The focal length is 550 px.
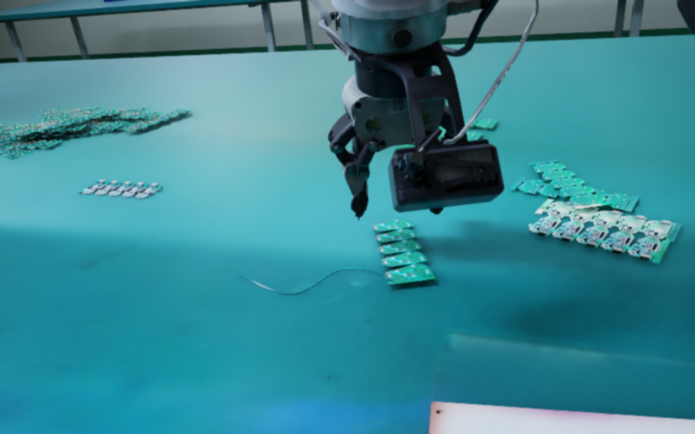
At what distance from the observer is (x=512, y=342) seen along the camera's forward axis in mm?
376

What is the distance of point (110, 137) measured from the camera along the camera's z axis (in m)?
0.892

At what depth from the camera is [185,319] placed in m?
0.436

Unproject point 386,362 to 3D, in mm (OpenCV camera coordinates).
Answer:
(27, 98, 371)

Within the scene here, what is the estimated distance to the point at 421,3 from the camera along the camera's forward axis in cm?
34.2

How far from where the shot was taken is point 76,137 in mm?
912

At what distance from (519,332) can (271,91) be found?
0.789 meters

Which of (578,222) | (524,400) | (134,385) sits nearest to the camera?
(524,400)

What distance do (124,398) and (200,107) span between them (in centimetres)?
72.8

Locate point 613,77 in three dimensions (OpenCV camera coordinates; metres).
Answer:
(0.441, -0.232, 0.914)

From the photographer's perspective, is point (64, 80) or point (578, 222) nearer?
point (578, 222)

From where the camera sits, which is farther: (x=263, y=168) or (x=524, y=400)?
(x=263, y=168)

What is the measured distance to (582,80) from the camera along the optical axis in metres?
0.913

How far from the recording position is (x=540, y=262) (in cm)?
45.7

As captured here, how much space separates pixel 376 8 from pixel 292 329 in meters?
0.232

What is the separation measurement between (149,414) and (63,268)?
243mm

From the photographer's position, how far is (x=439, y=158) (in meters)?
0.340
